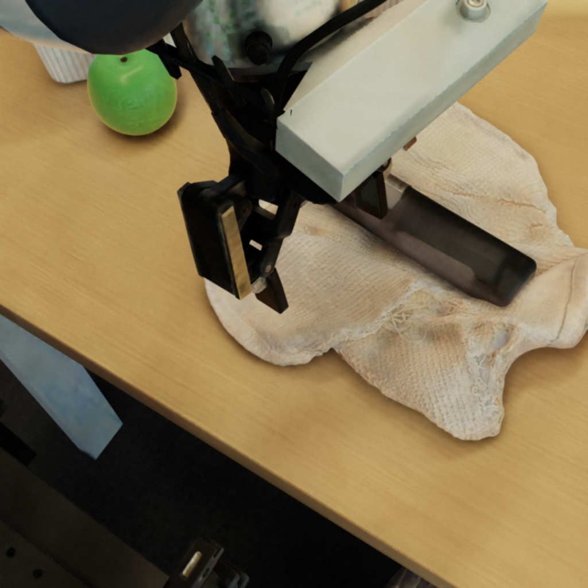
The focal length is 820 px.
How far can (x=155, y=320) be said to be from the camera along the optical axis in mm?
666

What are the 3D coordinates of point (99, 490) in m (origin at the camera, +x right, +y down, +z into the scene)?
(-0.320, 0.323, 1.352)

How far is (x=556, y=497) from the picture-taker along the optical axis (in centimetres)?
58.2

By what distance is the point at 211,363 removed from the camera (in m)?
0.646

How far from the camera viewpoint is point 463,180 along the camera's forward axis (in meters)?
0.692

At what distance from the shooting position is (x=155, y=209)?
719 mm

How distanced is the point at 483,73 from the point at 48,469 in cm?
119.7

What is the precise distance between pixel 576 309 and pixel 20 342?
696mm

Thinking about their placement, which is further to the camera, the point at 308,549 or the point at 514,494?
the point at 308,549

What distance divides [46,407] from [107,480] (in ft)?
0.758

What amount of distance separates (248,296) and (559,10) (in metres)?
0.434

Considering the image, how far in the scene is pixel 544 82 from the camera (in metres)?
0.765

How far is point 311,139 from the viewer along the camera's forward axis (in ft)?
1.033

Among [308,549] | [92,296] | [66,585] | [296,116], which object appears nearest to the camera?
[296,116]

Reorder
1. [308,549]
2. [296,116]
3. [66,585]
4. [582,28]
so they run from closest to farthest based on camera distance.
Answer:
[296,116] → [66,585] → [582,28] → [308,549]

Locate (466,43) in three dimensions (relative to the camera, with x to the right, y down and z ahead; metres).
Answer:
(0.072, -0.105, 0.342)

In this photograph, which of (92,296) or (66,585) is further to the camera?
(92,296)

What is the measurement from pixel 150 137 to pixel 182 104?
1.85 inches

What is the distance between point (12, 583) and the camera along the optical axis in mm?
563

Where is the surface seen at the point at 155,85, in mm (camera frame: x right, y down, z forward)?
(-120, -181, 715)

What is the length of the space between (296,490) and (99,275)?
24.6 centimetres

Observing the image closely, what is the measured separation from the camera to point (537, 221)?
0.667 meters

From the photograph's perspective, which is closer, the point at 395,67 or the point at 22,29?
the point at 22,29
